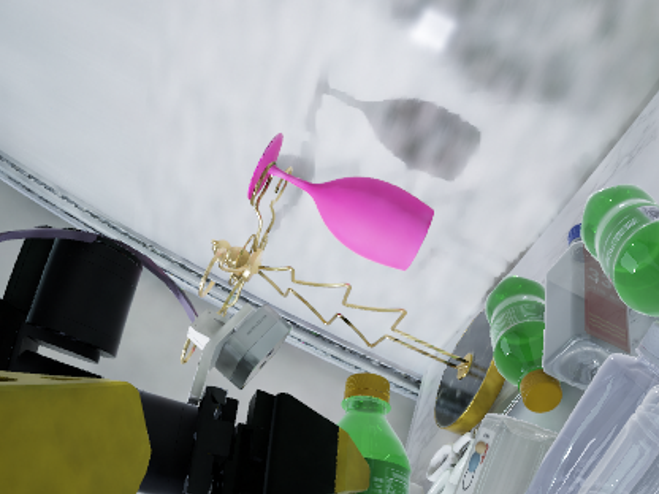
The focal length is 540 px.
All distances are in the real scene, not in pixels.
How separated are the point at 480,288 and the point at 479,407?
0.755 feet

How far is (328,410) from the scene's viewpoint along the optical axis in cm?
81.8

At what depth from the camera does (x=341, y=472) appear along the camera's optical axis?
25.2cm

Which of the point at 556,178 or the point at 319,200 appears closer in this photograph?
the point at 319,200

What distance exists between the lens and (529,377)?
360 millimetres

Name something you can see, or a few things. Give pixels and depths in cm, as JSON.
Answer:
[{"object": "gold cup rack", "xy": [469, 380], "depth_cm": 54.8}, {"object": "pink wine glass", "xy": [365, 214], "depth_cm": 48.7}]

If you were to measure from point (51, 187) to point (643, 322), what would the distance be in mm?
922

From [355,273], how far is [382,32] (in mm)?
354

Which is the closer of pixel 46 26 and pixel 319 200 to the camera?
pixel 319 200

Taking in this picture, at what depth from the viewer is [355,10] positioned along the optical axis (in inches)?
20.58

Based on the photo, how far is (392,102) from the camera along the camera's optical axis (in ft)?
1.894

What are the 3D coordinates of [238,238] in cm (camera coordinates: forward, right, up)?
(80.4, -13.8, 1.3)

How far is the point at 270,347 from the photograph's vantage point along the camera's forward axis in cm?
30.8

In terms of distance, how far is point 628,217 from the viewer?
29.1 centimetres

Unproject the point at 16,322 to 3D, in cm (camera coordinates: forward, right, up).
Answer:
(27.7, -18.5, -4.3)

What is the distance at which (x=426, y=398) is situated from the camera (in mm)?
753

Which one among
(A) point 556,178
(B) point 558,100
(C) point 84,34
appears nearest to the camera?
(B) point 558,100

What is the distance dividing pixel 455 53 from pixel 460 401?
0.368m
